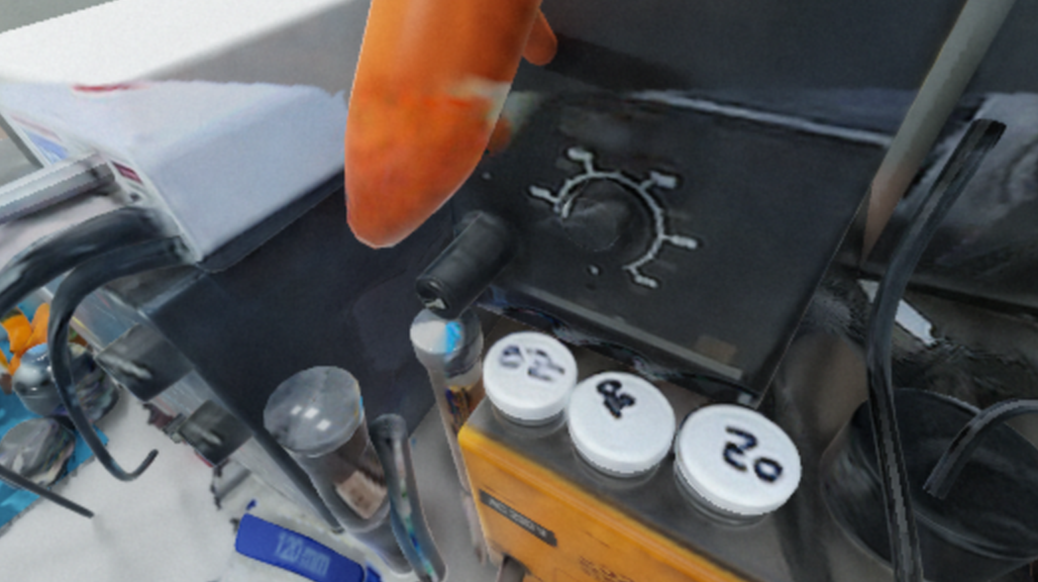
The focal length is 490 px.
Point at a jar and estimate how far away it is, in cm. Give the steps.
Location: (605, 406)
Edges: (591, 476), (642, 376)
Size in pixels = sqrt((642 - 591)**2 + (476 - 376)**2) = 112 px
True size ~ 3.3 cm
Depth = focal length * true size / size in pixels = 490 * 3.3 / 112 = 14.4 cm
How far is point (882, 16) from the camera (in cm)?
8.0
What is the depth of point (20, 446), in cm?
28.8
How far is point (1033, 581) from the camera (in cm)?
11.8
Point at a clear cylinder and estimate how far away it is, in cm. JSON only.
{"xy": [327, 416], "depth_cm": 14.0}
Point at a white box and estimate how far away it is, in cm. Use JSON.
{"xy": [254, 74], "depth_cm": 13.9}
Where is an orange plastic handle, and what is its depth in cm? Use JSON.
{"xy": [415, 48], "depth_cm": 4.9}
